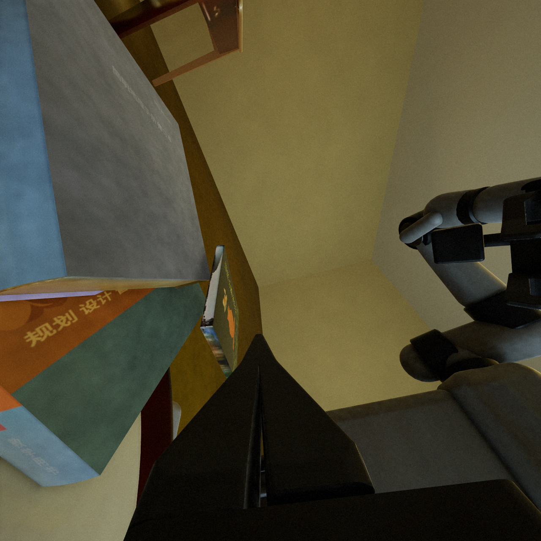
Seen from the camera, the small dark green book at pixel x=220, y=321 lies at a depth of 15.3 centimetres.
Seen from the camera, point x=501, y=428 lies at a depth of 25.1 centimetres.
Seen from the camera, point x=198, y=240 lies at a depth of 18.5 centimetres.
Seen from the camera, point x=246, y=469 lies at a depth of 3.5 centimetres.
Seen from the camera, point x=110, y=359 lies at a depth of 11.5 centimetres.
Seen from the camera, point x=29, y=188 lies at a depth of 6.6 centimetres.
